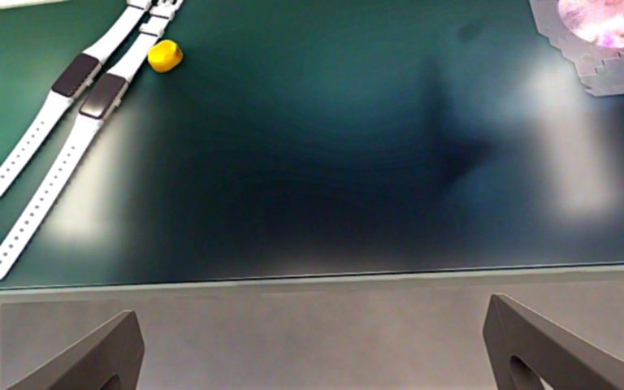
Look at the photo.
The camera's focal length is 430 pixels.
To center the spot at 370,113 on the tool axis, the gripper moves 4.5 cm to the right and 1.6 cm down.
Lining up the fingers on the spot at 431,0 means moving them 10.0 cm to the right and 5.3 cm up.
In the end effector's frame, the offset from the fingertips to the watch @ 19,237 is 20.7 cm to the left, 9.2 cm down and 17.7 cm forward.
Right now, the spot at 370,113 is 22.5 cm from the gripper tips.
